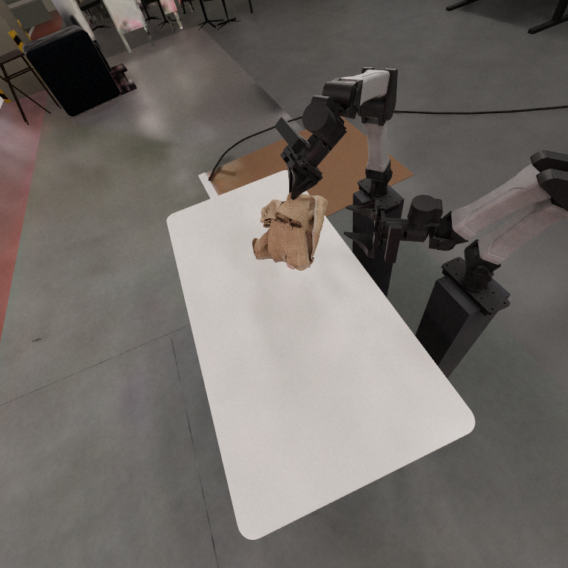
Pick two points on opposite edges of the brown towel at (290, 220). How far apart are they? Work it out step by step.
Real span ≈ 18.9 cm
Endpoints: (280, 261), (296, 197)
Apparent span = √((296 - 280)² + (261 - 197)²) = 66 px
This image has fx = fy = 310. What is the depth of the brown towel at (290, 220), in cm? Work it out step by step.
Depth = focal length · real span / apparent span = 310 · 18.9 / 66 = 88.8 cm
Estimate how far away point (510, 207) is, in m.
0.663
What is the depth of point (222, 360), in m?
0.929
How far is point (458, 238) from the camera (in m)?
0.751
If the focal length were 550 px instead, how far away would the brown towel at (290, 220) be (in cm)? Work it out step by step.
Depth = focal length · real span / apparent span = 550 · 18.9 / 66 = 157.5 cm
